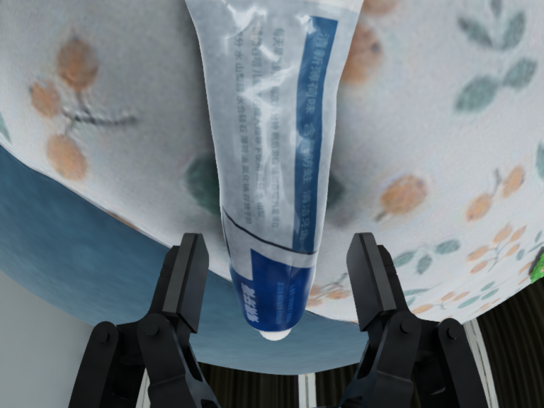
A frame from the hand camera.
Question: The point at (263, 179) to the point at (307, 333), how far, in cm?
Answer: Close to 22.9 centimetres.

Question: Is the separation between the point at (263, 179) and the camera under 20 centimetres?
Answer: yep

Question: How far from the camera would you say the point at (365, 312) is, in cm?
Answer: 8.3 centimetres from the camera.

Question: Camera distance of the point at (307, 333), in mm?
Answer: The depth is 241 millimetres.

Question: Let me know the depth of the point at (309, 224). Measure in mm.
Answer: 81 millimetres from the camera.

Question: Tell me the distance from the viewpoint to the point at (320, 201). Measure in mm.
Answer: Roughly 80 millimetres from the viewpoint.

